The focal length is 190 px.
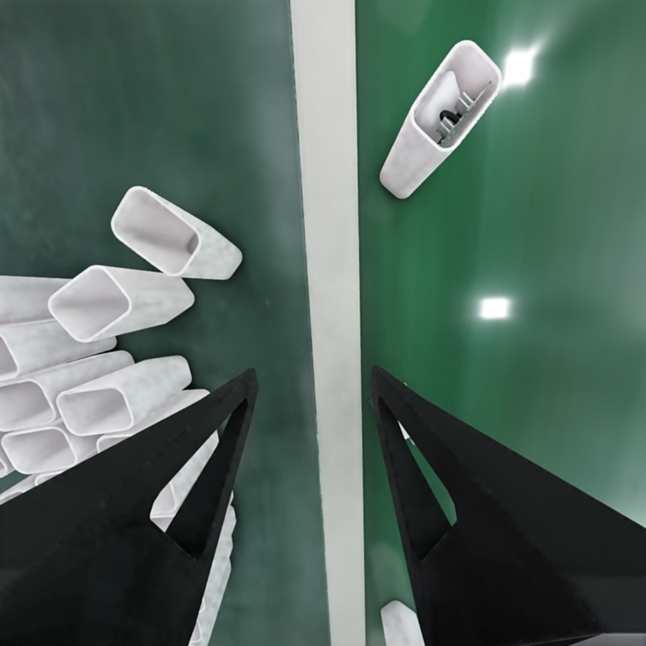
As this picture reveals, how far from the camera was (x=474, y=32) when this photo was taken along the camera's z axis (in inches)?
5.17

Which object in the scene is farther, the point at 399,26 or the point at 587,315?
the point at 587,315

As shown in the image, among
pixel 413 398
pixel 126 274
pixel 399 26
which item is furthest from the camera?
pixel 399 26

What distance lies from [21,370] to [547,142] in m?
0.380

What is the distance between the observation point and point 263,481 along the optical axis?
0.621 feet

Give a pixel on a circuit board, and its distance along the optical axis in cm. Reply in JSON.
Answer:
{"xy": [434, 111], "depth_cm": 9.9}

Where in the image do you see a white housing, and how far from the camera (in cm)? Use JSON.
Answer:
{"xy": [130, 302], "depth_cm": 10.4}

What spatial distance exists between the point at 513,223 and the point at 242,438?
0.240 m

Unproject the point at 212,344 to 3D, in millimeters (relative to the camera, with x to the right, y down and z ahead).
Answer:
(-95, 19, 164)

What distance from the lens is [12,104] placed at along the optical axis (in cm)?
13.2

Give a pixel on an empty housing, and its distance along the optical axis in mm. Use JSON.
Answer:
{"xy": [125, 397], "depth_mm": 113}

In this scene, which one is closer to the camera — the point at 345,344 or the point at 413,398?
the point at 413,398

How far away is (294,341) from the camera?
16.4 centimetres

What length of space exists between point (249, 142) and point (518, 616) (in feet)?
0.721

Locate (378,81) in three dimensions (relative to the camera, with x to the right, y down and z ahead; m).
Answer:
(0.039, -0.172, 0.136)

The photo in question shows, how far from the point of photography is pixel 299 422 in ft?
0.583

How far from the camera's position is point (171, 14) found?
124mm

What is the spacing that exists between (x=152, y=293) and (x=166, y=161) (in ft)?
0.333

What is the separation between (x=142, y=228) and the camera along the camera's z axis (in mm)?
111

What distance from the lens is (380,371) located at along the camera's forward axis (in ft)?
0.279
